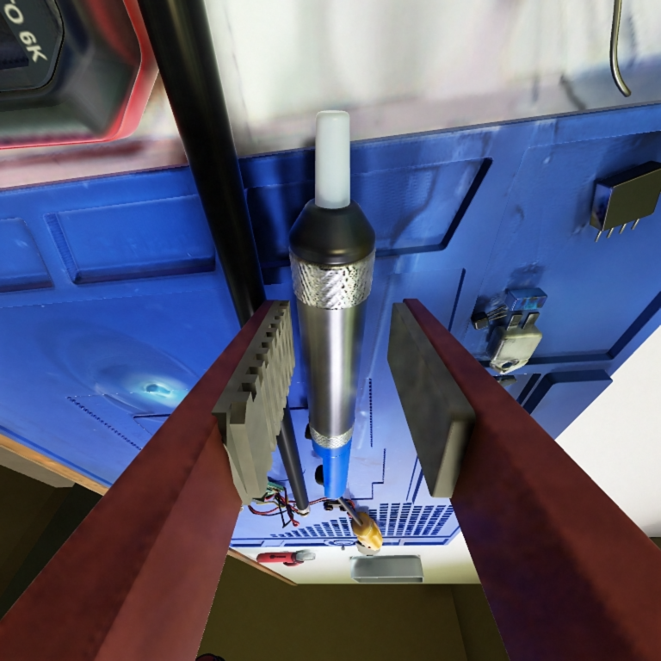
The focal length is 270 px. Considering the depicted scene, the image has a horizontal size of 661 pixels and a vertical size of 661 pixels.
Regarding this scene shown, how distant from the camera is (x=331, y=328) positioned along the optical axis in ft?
0.208

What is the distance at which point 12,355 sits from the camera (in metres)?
0.103

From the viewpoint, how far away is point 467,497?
37mm

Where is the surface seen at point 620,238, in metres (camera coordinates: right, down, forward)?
(0.078, -0.024, 0.071)

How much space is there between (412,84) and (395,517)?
12.52 inches

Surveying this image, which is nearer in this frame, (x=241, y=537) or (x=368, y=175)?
(x=368, y=175)

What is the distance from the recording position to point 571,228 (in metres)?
0.069

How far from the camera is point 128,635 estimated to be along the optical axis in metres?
0.019

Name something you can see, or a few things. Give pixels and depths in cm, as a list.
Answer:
- rectangular electronic component (613, 196): 5.8 cm
- long black rod (206, 132): 4.6 cm

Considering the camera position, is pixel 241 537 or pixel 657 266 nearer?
pixel 657 266

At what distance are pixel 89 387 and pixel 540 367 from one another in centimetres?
18.8

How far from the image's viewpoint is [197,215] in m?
0.068

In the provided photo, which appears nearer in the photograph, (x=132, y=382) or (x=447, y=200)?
(x=447, y=200)

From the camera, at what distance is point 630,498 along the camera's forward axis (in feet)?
0.733

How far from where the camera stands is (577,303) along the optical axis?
0.086 meters

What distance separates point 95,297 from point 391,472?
18.6 cm

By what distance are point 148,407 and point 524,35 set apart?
0.174 m

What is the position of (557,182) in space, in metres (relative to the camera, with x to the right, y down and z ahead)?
(0.053, -0.035, 0.062)
